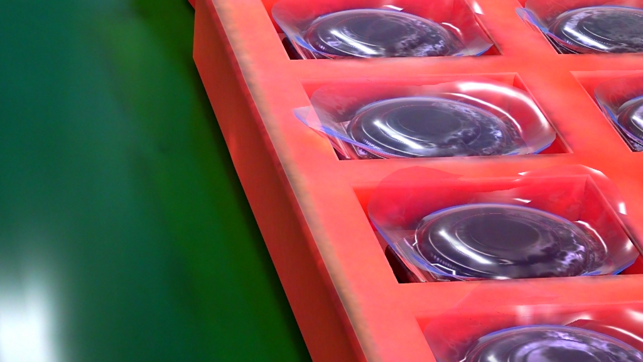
[request] What's the z-distance of the spot at pixel column 399, row 312 from the camera in centimetres? No need to be exact.
[reply] 56
[request] Tell me which of the spot at pixel column 244, row 343 and the spot at pixel column 518, row 84 sits nearer to the lens.
[reply] spot at pixel column 244, row 343
[request] What is the depth value of the spot at pixel column 212, row 255 in centimetres? No need to be exact.
[reply] 64
[request] Of the spot at pixel column 134, row 39 and the spot at pixel column 313, row 330, which is a longer way from the camera?
[reply] spot at pixel column 134, row 39
